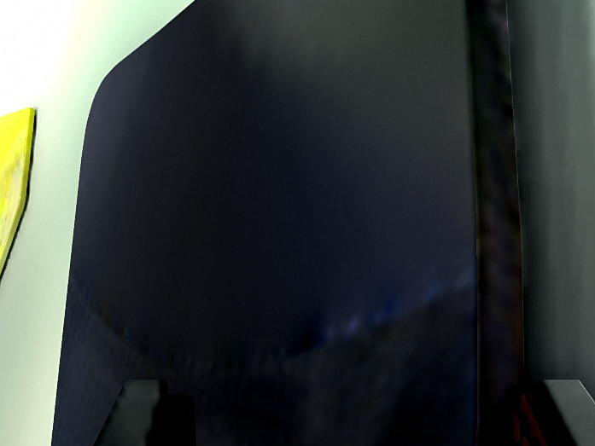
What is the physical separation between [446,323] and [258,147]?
0.189ft

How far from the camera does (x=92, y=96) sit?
25.6cm

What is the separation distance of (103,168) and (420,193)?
12.5cm

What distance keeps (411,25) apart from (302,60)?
27 mm

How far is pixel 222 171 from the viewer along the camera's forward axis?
15.1cm

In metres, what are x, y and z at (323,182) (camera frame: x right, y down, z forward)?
(0.004, -0.006, 0.122)

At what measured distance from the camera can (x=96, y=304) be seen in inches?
7.69

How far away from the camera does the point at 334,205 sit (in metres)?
0.118

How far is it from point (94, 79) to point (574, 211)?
0.611 ft

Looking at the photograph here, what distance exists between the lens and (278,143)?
13.5cm

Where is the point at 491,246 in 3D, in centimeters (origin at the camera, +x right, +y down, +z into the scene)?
(2.3, 0.3, 9.4)

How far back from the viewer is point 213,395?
0.456 feet

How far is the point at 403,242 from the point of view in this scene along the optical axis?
0.340ft

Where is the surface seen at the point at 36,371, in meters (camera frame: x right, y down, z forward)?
(-0.079, 0.045, 0.248)

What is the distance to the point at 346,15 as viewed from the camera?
12.4cm

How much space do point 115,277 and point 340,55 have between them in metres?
0.089

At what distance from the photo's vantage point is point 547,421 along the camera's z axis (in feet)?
0.271
